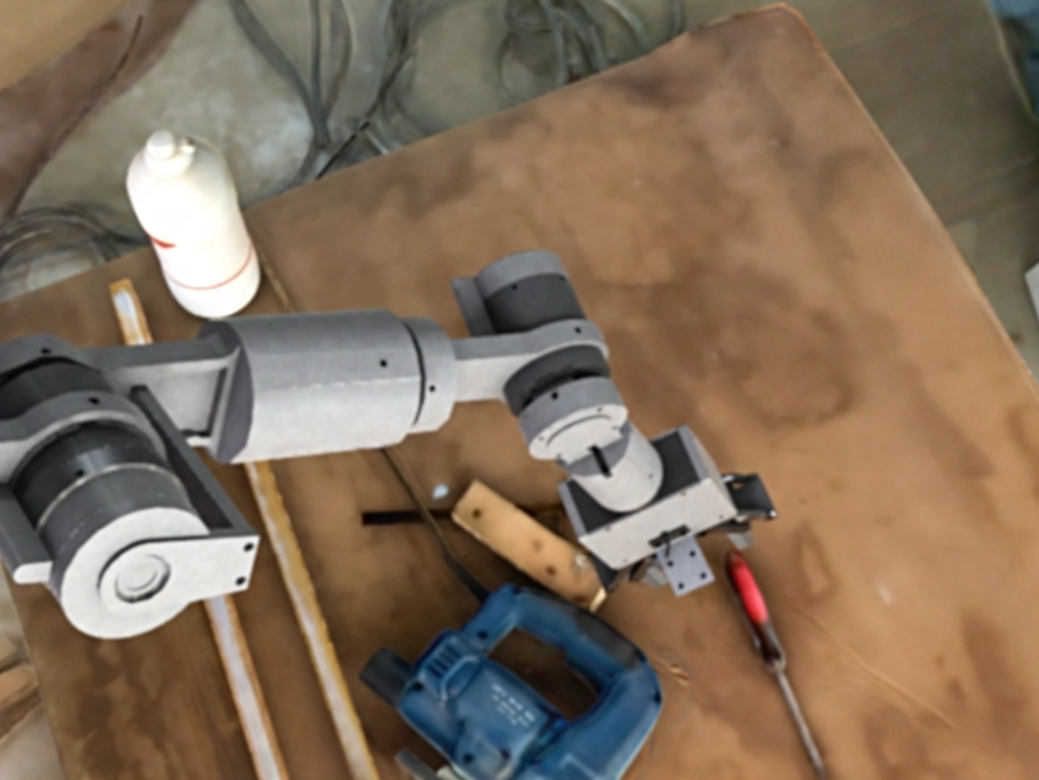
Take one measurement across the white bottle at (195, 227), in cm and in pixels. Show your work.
Real size: about 7.3 cm
Edges: (153, 242), (239, 212)
Size in pixels = sqrt((239 - 153)^2 + (242 - 212)^2) = 91 px
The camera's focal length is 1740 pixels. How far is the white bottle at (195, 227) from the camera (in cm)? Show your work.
Distance from the camera = focal length * real size / size in pixels = 1740 * 7.3 / 91 = 139.6 cm
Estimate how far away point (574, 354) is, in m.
0.936
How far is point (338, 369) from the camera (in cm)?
84.7
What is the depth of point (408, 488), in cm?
142.2
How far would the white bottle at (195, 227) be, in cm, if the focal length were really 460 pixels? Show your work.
Distance from the camera = focal length * real size / size in pixels = 460 * 7.3 / 91 = 36.9 cm
